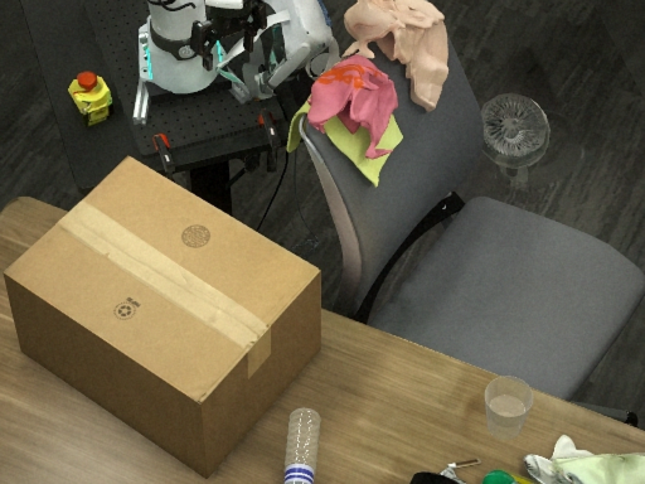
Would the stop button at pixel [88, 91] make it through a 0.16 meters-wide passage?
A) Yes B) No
A
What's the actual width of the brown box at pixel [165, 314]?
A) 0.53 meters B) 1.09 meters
A
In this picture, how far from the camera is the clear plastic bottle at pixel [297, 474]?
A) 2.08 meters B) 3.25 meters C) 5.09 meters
B
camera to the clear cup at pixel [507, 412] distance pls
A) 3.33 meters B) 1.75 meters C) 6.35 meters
A
